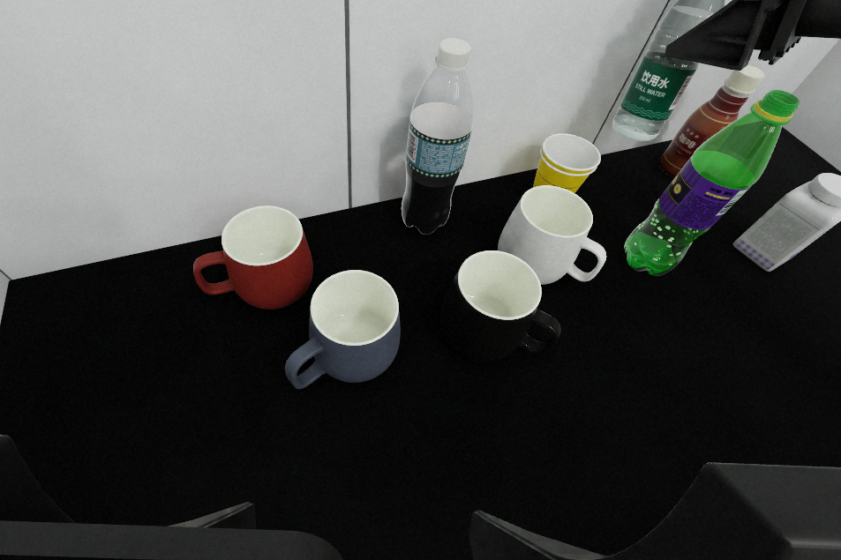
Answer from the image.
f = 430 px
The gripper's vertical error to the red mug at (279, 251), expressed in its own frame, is 32 mm down.
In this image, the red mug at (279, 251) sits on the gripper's left.
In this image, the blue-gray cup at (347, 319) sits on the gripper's left.
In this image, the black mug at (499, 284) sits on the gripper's right.
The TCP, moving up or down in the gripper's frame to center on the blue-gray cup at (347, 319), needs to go 89 mm down.
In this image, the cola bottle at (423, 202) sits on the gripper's right.
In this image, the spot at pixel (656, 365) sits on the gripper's right.
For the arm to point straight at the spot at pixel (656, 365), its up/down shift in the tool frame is 135 mm down.
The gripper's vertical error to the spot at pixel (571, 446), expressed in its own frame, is 177 mm down.
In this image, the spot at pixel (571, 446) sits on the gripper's right.
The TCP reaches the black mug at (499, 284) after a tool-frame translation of 137 mm right, 53 mm down and 337 mm forward.
